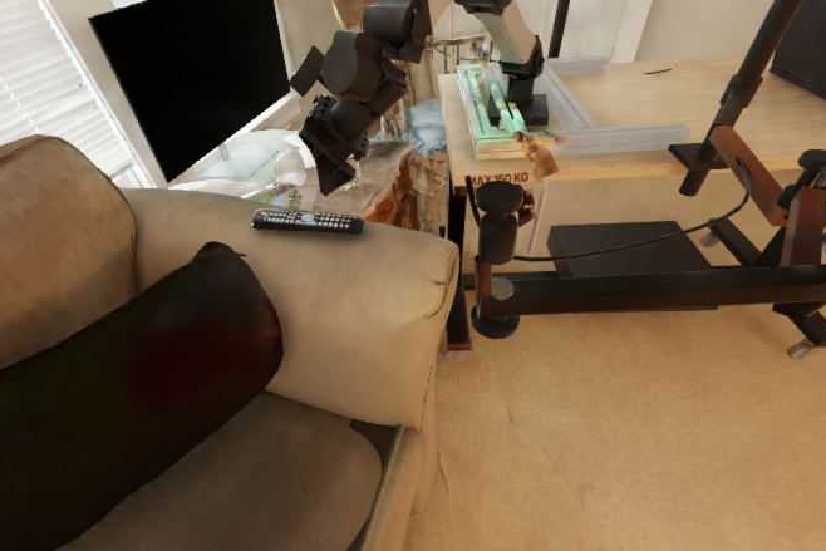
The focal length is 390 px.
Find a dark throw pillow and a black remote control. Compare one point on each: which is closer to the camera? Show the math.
Dark throw pillow: pixel (157, 372), depth ≈ 54.1 cm
Black remote control: pixel (270, 220), depth ≈ 72.4 cm
Comparison: 54.1 < 72.4
Closer to the camera: dark throw pillow
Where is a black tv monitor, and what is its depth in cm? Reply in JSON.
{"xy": [200, 57], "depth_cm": 98.6}
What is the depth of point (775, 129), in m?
0.833
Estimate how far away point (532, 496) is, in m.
1.022
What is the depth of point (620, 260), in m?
1.299
